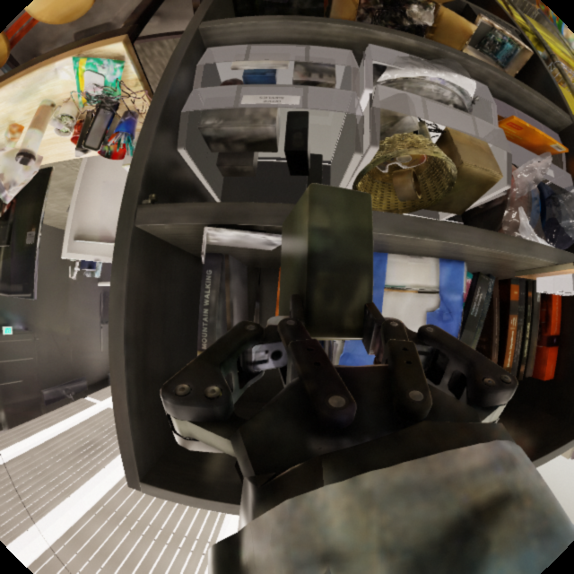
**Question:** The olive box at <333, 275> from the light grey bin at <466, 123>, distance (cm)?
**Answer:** Somewhere around 40.9 cm.

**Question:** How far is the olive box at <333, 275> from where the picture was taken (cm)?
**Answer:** Looks like 14.8 cm.

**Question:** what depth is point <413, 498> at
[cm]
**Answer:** Roughly 2.4 cm from the viewpoint.

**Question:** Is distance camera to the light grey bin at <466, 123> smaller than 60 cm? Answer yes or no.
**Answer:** Yes.

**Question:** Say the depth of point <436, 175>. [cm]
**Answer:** Maybe 39.5 cm.

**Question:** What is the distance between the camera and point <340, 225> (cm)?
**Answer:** Its depth is about 15.0 cm.

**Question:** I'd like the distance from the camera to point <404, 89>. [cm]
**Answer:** 34.2 cm, roughly.

